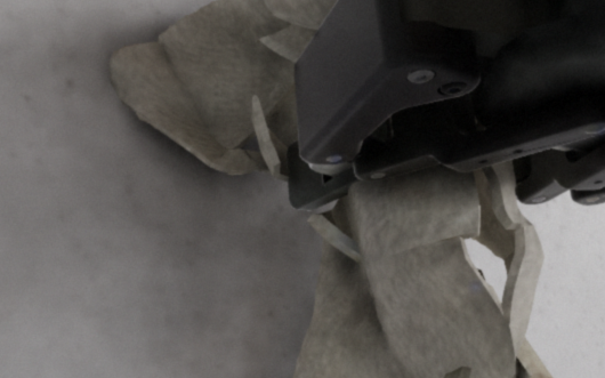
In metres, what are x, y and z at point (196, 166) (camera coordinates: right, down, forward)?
(-0.036, -0.008, 0.267)

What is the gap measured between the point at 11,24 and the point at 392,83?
15.2 cm

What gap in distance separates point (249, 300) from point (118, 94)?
0.267ft

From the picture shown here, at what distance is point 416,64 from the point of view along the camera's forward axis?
0.471ft

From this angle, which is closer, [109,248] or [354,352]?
[354,352]

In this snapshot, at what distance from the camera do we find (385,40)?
145mm

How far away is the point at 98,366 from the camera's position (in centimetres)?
22.8

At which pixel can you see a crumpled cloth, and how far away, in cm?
[421, 370], 21.1 cm

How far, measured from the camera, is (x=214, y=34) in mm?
271

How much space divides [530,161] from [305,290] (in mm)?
88

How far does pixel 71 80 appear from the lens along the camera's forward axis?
0.254 metres

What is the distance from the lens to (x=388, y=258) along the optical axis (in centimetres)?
20.4

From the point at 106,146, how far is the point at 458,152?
0.121m

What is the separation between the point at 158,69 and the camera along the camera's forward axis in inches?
10.45

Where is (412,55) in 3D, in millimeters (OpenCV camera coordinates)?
(20, -25, 142)

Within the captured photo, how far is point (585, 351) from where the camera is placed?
333mm

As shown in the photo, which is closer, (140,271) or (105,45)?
(140,271)
